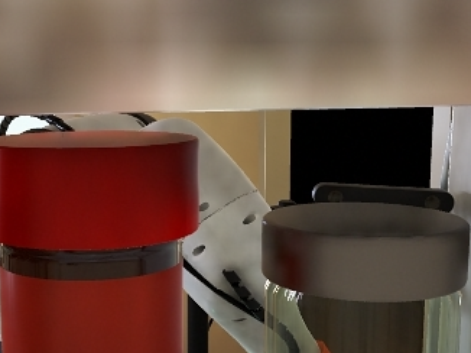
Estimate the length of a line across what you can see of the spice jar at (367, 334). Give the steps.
Real size ~ 4.0 cm
Edge pixels: (264, 334), (460, 334)
Size in the image = 460 - 264 = 196 px
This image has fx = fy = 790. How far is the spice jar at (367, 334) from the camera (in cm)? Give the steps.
Depth = focal length * real size / size in the image = 790 * 4.0 / 196 = 16.1 cm
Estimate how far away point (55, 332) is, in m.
0.152
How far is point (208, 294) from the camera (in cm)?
68.9
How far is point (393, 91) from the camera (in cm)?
13.6
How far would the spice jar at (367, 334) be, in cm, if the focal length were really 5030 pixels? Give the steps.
Depth = focal length * real size / size in the image = 5030 * 4.0 / 196 = 102.7 cm
